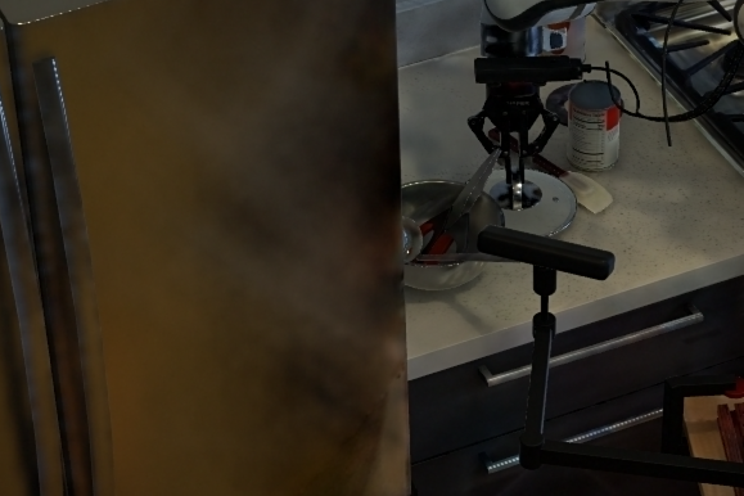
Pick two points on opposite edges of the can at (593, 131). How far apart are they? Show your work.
Real size ≈ 13.5 cm
Edges: (593, 79), (593, 173)
Size in the image = 173 - 79 = 94 px
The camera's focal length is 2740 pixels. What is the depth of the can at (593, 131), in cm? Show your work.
Depth = focal length * real size / size in the image = 2740 * 13.5 / 94 = 393.5 cm
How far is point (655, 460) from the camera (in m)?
3.265
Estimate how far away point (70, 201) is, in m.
2.887
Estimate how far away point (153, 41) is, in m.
2.879
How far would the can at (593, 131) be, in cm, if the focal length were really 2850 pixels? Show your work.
Depth = focal length * real size / size in the image = 2850 * 13.5 / 94 = 409.3 cm
